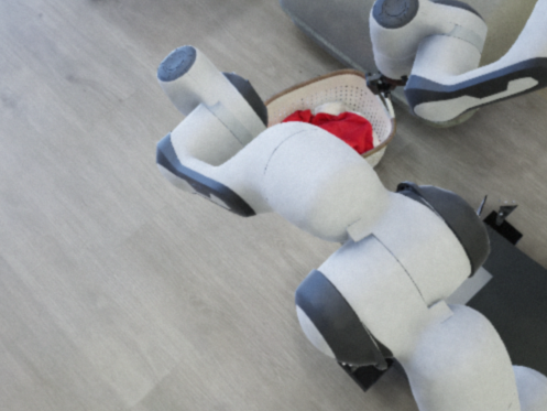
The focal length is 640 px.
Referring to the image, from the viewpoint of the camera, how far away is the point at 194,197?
1529 mm

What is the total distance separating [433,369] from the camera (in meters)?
0.610

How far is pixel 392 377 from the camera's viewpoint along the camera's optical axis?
1.325 m

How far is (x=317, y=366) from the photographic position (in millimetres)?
1345

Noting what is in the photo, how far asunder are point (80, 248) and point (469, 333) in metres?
1.090

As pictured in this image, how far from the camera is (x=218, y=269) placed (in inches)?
57.09

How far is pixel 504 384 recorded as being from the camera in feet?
2.065

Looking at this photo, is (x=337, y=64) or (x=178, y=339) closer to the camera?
(x=178, y=339)

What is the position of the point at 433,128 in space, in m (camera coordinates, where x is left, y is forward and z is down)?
(-0.396, 1.562, -0.191)

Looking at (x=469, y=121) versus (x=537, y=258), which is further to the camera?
(x=469, y=121)

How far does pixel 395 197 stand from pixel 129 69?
121.4cm

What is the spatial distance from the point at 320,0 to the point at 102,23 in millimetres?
671

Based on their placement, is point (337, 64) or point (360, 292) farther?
point (337, 64)

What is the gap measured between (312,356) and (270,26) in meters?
0.893

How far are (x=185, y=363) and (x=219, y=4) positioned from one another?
0.982 m

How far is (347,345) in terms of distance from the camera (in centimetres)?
61.3

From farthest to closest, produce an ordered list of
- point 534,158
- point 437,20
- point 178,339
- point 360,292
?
point 534,158 > point 178,339 > point 437,20 > point 360,292

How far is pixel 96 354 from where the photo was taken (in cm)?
139.0

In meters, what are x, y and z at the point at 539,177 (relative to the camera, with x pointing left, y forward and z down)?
(-0.631, 1.487, -0.065)

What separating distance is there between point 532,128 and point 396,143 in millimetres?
336

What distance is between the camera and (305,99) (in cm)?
150.9

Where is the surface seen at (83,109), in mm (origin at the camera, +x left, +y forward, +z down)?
(492, 1656, -248)

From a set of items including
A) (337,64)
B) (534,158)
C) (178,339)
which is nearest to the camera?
(178,339)
